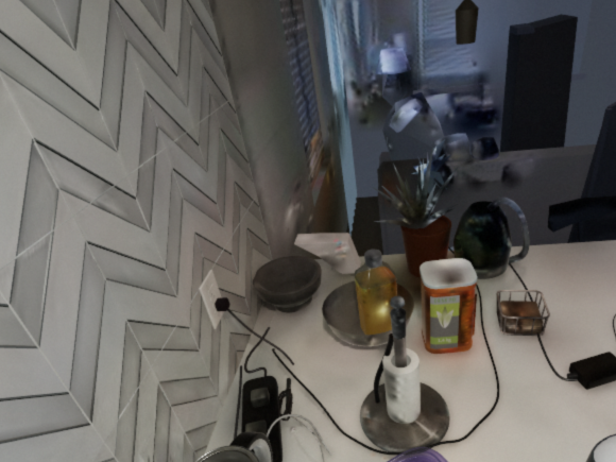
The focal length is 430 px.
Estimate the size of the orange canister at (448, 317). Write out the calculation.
True size ≈ 24.3 cm
Edge pixels: (447, 259), (450, 352)
Apparent size = √((450 − 447)² + (352 − 259)²) = 93 px
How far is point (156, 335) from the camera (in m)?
0.782
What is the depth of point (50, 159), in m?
0.561
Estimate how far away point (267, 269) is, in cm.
136.1
